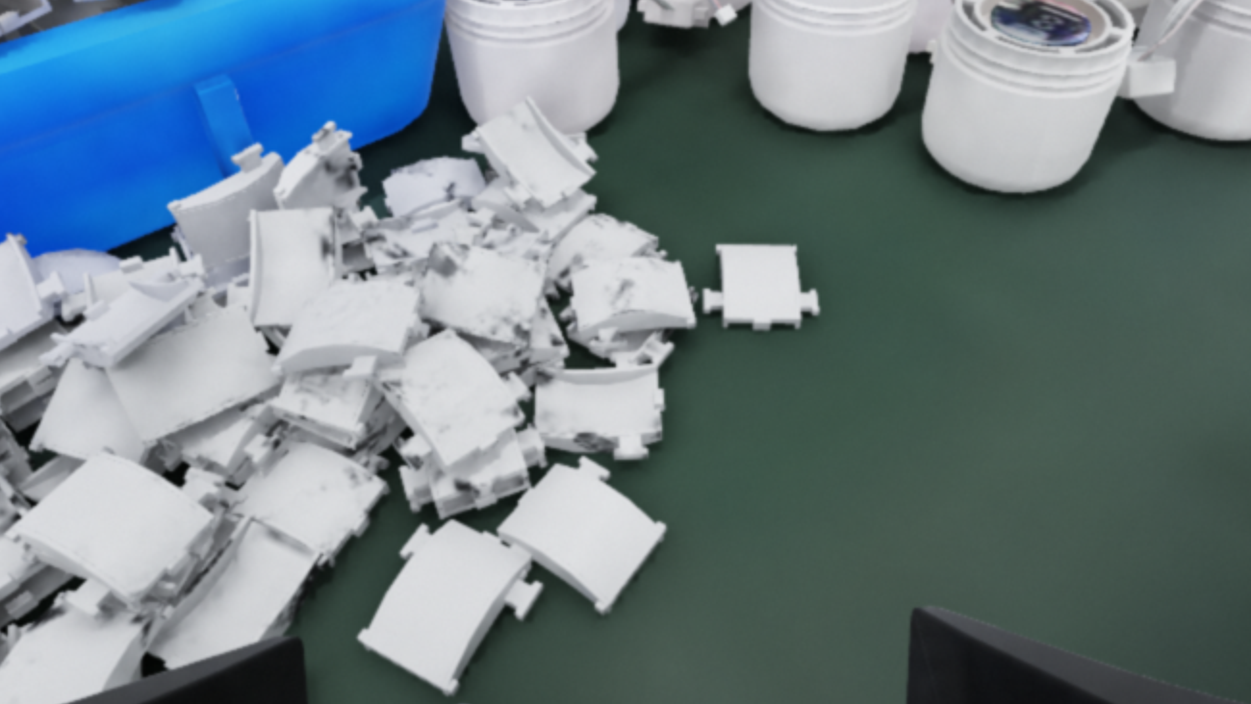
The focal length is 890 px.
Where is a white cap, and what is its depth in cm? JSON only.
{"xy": [131, 326], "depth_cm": 19.6}
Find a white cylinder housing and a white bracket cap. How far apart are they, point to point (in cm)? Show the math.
White cylinder housing: at (1019, 70), depth: about 24.9 cm
White bracket cap: at (745, 281), depth: about 24.3 cm
Offset in the image plane: about 9.7 cm
Depth offset = 24.9 - 24.3 = 0.6 cm
Total distance = sqrt(offset in the image plane^2 + depth offset^2) = sqrt(9.7^2 + 0.6^2) = 9.7 cm
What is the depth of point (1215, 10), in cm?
27.6
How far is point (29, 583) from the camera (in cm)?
18.7
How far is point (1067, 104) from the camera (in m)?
0.252
